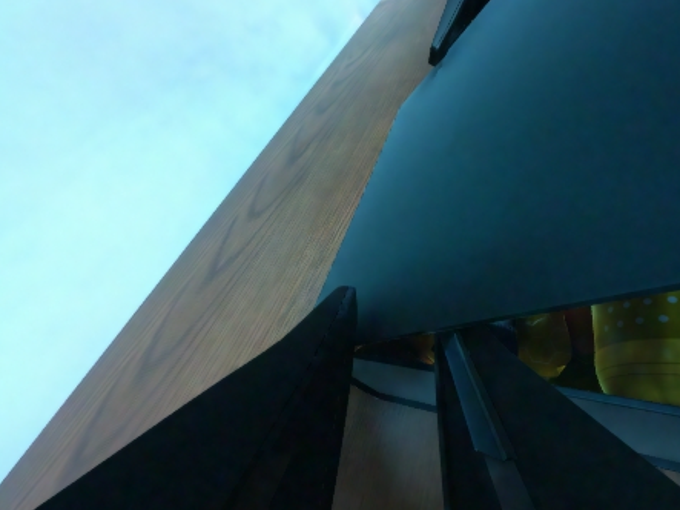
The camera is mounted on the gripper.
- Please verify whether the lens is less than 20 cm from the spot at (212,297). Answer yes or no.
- No.
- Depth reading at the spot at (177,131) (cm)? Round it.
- Maybe 54 cm.
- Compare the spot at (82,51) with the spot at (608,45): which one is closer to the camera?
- the spot at (608,45)
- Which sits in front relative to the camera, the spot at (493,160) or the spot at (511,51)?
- The spot at (493,160) is nearer the lens.
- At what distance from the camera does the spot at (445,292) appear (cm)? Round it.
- The depth is 7 cm.
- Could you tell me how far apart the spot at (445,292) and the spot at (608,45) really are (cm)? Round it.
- 6 cm
